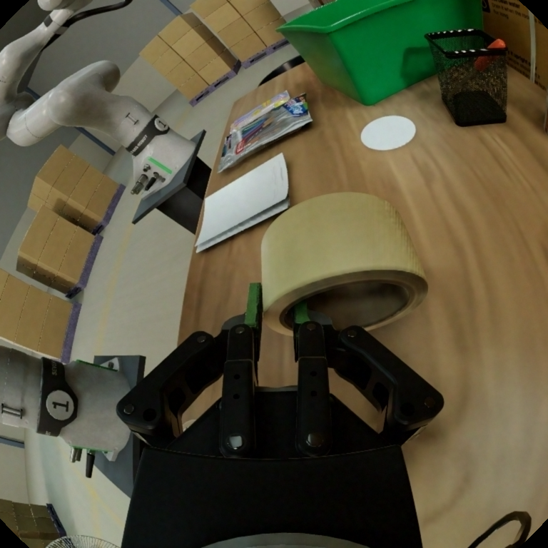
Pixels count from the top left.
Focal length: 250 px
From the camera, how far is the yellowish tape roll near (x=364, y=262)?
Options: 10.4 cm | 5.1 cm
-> 10.4 cm
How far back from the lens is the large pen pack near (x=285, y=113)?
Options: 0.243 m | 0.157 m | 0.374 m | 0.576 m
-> 0.374 m
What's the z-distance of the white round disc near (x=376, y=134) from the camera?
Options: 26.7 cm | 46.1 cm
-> 26.7 cm
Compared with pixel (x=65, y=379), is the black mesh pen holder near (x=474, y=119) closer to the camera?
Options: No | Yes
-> Yes
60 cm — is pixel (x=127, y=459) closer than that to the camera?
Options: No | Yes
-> Yes
